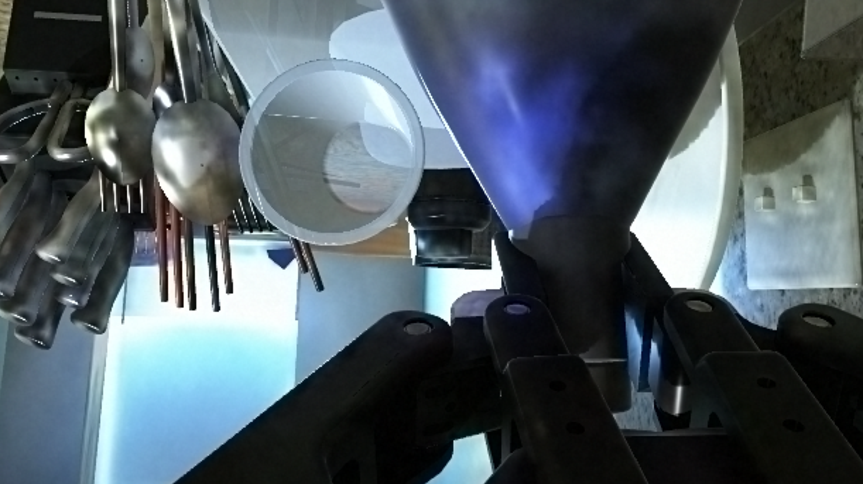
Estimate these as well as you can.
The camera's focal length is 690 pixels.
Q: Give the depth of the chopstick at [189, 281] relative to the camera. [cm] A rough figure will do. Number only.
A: 44
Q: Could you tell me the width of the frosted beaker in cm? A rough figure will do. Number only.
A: 8
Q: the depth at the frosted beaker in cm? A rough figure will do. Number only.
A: 37
